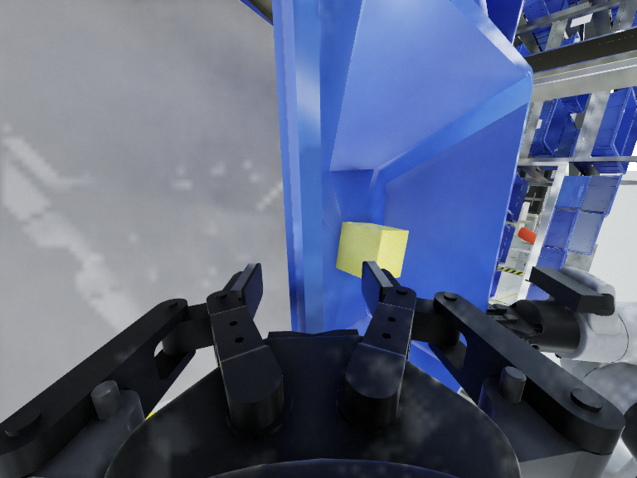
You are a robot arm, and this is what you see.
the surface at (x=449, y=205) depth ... 13.1 inches
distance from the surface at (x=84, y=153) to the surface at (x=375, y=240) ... 11.8 inches
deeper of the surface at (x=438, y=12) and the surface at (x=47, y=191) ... the surface at (x=47, y=191)
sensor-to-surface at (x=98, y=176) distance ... 9.6 inches
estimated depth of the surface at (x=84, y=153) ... 9.2 inches
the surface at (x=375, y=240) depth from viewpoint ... 10.4 inches
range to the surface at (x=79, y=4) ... 8.3 inches
